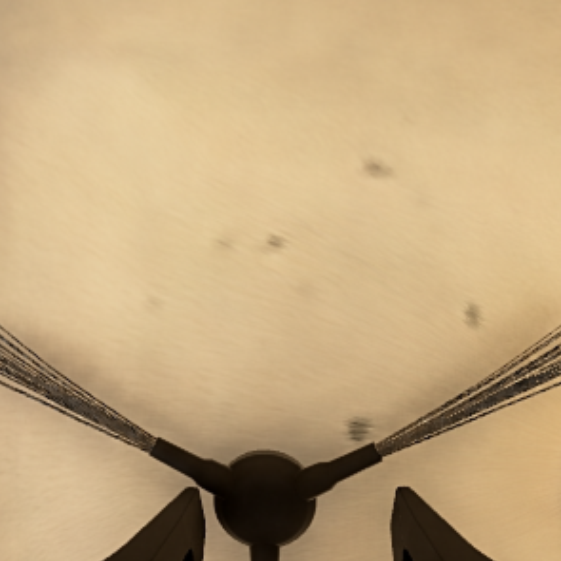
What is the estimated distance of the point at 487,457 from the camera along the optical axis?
0.399 ft

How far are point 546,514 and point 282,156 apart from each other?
132 millimetres

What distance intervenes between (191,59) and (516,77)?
0.073 metres

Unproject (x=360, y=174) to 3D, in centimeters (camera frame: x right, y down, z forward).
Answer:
(1.9, -2.6, 11.3)

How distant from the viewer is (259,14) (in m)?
0.091

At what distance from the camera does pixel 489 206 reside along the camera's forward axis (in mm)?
113

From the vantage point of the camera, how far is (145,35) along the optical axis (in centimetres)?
9.7

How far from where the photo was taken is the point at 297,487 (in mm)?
103

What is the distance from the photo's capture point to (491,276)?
11.7cm

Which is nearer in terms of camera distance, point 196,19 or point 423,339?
point 196,19

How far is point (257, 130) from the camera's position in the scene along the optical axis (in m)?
0.111

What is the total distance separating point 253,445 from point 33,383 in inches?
2.28

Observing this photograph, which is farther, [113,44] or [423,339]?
[423,339]

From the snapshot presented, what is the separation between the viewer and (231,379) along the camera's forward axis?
117 millimetres

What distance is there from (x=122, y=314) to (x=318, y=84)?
72 mm

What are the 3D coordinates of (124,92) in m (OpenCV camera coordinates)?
(-0.037, -0.047, 0.106)
